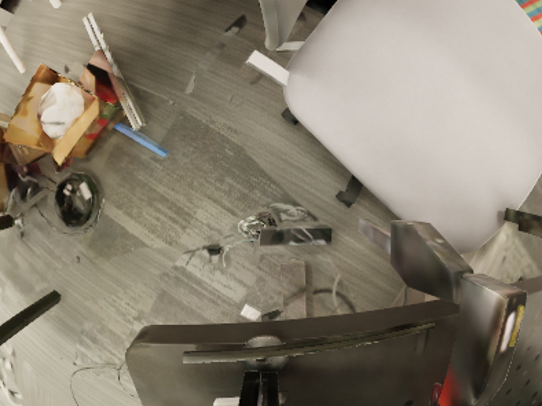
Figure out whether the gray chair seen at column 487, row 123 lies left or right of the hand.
My answer: right.
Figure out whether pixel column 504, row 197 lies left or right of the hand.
My answer: right.
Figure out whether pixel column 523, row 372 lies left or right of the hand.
My answer: right.
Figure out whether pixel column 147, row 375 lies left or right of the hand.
My answer: left.
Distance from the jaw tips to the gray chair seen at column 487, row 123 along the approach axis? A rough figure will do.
21 centimetres or so.
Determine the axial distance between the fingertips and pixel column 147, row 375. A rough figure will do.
Approx. 1 centimetre.
